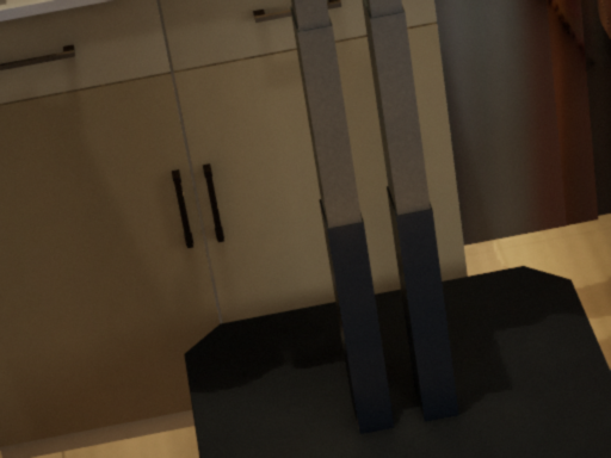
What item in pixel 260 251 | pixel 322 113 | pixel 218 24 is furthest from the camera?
pixel 260 251

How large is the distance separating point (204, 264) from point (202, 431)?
1.120 feet

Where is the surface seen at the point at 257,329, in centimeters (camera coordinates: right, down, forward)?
(-7.4, 15.5, 338.8)

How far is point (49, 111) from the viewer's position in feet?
10.70

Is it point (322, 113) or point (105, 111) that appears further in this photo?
point (105, 111)

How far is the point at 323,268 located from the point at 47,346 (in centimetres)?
45.4

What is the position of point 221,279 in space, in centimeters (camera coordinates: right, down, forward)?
(-13.2, 8.0, 345.5)

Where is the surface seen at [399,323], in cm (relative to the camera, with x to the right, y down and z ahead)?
(14.3, 14.4, 334.9)

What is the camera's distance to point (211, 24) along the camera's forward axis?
3.22 meters

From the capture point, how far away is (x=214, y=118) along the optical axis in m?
3.30

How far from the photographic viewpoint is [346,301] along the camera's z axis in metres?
3.01

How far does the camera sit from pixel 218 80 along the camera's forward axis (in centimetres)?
327.1

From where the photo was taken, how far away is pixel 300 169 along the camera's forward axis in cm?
337.0

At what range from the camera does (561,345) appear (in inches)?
127.78

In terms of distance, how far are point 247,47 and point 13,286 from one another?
0.54 meters

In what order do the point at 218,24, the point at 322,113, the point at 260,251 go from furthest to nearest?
the point at 260,251
the point at 218,24
the point at 322,113

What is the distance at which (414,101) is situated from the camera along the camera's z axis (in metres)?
2.87

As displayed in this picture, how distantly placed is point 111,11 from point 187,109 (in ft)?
0.65

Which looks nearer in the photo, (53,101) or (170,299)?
(53,101)

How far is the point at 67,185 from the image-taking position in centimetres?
333.0

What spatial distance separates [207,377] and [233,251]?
0.758 ft

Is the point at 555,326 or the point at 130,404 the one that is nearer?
the point at 555,326

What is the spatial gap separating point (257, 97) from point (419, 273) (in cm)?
45.1
